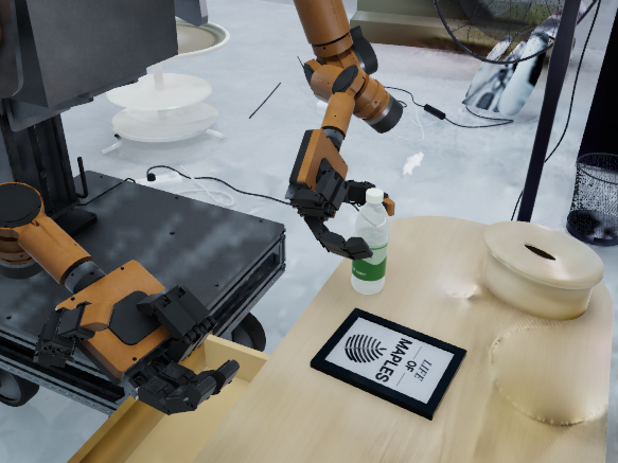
Determine whether the clear water bottle at x=377, y=238 is positioned at a distance of less than 160 centimetres from the camera.
yes
The round tiered stand at x=166, y=106 farther than the spot at pixel x=182, y=389 by? Report lengths in cm. No need to be exact. Digits only.
187
Which is more close to camera, the spot at pixel x=103, y=149 or the black mesh waste bin at x=581, y=229?
black mesh waste bin at x=581, y=229
which of the spot at pixel x=154, y=184 and the spot at pixel x=165, y=459 does the camera see from farther away
spot at pixel x=154, y=184
Which is the closer of the two, the spot at pixel x=505, y=284 or the spot at pixel x=207, y=130?
spot at pixel x=505, y=284
Determine whether the spot at pixel x=222, y=401 is located at a distance greater than 200 centimetres from the camera.
no
What distance is there between the spot at pixel x=154, y=184 and the clear water bottle at x=377, y=238? Report lengths in cm. No need to be exact. Digits only.
153
Estimate how far the black mesh waste bin at x=581, y=229 lies from the spot at pixel x=165, y=459 in the physical scene. Report lengths in cm. No need to be exact. Digits only.
177
